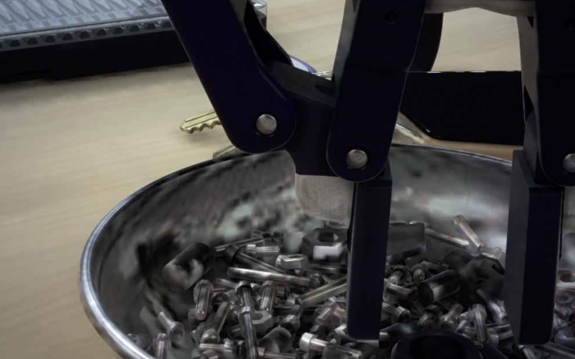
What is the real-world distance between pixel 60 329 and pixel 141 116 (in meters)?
0.156

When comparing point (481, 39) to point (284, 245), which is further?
point (481, 39)

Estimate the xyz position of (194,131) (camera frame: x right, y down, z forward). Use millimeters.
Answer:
(-34, -18, 494)

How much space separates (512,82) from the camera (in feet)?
1.605

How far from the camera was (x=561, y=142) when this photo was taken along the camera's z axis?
26.5 cm

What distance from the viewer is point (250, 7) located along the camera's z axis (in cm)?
27.9

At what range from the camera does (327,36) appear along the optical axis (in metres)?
0.606

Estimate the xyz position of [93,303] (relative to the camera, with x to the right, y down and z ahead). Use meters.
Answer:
(-0.043, 0.028, 0.303)

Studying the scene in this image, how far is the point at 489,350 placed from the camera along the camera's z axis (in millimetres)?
316

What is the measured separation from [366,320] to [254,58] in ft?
0.206

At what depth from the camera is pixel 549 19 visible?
25.1 cm

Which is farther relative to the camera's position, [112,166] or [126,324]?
[112,166]

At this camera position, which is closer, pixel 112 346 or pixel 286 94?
pixel 286 94

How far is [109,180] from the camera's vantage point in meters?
0.460

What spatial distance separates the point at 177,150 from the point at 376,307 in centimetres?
21.2

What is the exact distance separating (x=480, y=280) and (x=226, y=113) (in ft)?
0.348

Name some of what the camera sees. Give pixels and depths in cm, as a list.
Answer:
- large screw [309,301]: 33.4 cm

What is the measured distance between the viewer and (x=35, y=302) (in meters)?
0.385
